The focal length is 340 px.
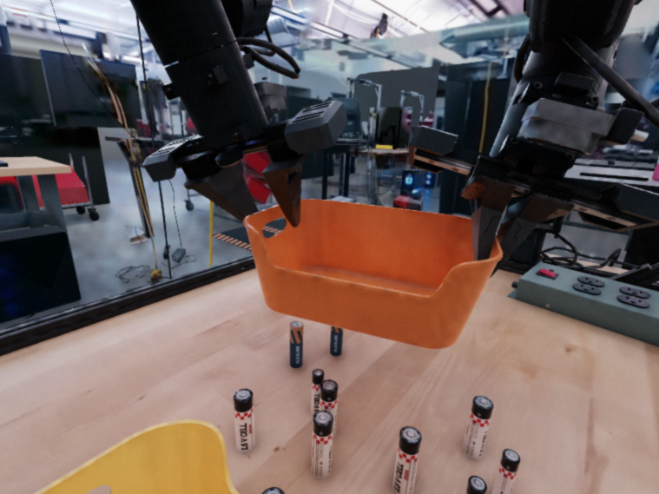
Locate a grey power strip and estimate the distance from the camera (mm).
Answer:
(601, 309), 451 mm

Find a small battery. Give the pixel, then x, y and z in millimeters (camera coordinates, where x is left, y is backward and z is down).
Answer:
[504, 490], at (-114, -222, 159)

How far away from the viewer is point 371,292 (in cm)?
24.9

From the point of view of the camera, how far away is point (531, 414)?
308 mm

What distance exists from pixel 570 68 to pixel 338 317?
0.825ft

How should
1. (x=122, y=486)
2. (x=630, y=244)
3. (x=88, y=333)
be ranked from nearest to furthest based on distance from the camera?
(x=122, y=486), (x=88, y=333), (x=630, y=244)

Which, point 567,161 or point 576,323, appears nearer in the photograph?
point 567,161

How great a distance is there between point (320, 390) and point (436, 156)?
0.21m

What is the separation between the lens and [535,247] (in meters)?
0.61

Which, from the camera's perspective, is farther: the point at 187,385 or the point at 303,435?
the point at 187,385

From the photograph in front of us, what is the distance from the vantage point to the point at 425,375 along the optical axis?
1.158 ft

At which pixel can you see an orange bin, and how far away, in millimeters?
(423,303), 239 millimeters

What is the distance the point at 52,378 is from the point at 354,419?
29.3 cm

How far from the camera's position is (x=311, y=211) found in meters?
0.39

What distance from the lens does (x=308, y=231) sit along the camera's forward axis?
1.278 feet

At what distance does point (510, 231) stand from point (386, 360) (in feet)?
0.63

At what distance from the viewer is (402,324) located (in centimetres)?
25.3

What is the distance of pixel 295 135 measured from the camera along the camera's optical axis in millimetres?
243

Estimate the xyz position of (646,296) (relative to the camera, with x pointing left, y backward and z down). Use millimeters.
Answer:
(-431, -462, 67)

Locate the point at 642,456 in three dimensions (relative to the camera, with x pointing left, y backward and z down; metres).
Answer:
(-0.249, -0.271, 0.167)
